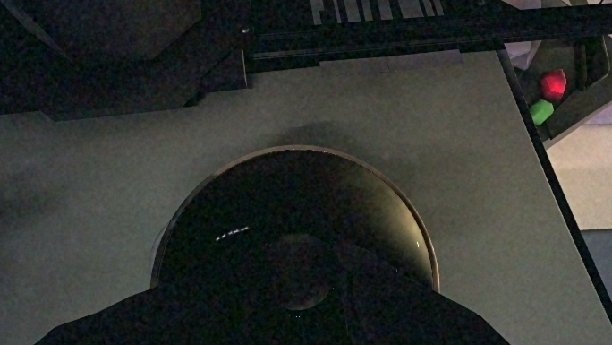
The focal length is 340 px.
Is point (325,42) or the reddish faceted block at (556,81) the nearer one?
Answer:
Point (325,42) sits closer.
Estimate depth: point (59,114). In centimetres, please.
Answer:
Estimated at 24 cm.
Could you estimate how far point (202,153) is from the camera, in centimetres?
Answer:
Approximately 26 cm.
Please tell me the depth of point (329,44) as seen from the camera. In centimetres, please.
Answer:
It's 29 cm away.
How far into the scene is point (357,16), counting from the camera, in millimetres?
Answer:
320 mm, roughly.
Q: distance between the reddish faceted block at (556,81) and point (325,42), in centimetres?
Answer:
roughly 42 cm
